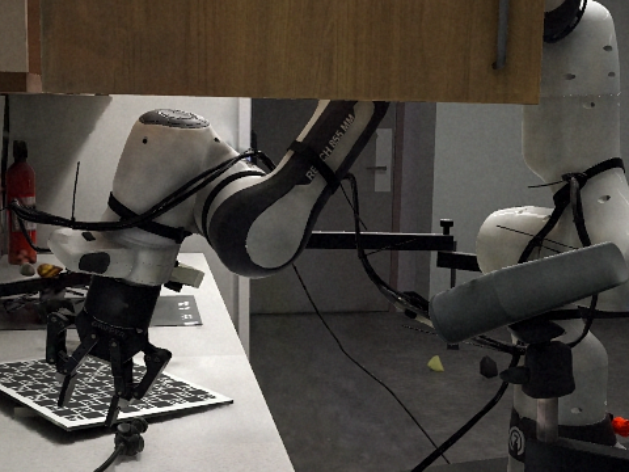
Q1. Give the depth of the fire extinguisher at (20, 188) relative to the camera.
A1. 272.9 centimeters

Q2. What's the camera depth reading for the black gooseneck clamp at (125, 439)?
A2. 129.2 centimeters

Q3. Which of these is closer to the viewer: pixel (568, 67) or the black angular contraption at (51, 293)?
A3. Pixel (568, 67)

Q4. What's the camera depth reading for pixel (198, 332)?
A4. 201.2 centimeters

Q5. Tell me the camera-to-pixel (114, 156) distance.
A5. 296.4 centimeters

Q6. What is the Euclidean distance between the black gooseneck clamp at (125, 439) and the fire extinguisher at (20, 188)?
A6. 160.9 centimeters

